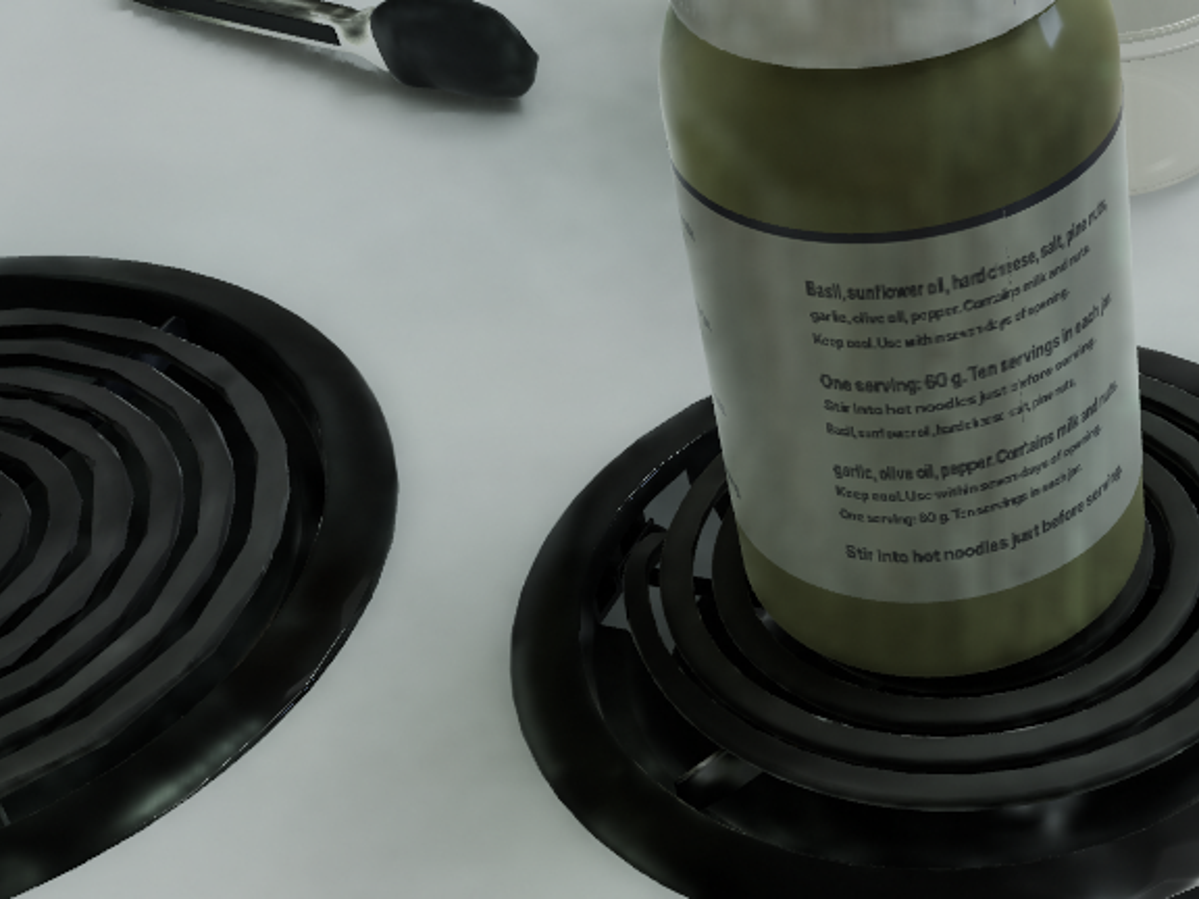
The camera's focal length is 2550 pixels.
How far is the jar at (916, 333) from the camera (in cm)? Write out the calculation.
Real span ~ 8.2 cm
Endpoints: (703, 344), (1134, 322)
Span in the image = sqrt((1134 - 703)**2 + (344 - 322)**2) = 432 px
Distance from the camera = focal length * real span / span in the image = 2550 * 8.2 / 432 = 48.4 cm
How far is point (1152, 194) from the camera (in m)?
0.672
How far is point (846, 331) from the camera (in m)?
0.458
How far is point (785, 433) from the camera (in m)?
0.482
